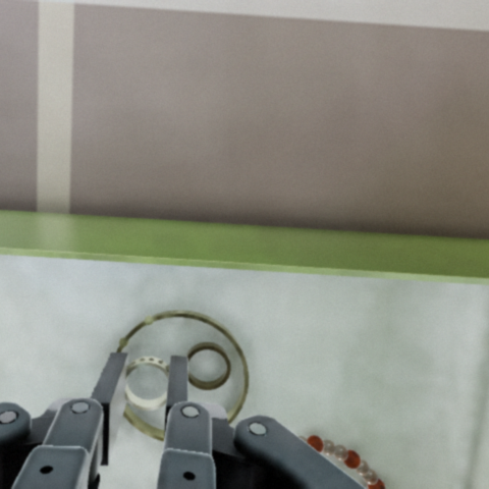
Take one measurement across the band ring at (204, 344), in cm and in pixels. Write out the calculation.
Physical size ≈ 2.1 cm
Edges: (206, 342), (211, 390)
Size in pixels = √((211 − 206)² + (390 − 342)²) = 48 px
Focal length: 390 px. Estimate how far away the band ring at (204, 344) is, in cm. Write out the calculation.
Distance from the camera = focal length × physical size ÷ size in pixels = 390 × 2.1 ÷ 48 = 17.1 cm
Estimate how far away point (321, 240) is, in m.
0.136
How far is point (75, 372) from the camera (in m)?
0.176
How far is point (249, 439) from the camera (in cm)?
10.1
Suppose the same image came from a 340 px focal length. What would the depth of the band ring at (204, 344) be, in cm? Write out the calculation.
Distance from the camera = focal length × physical size ÷ size in pixels = 340 × 2.1 ÷ 48 = 14.9 cm
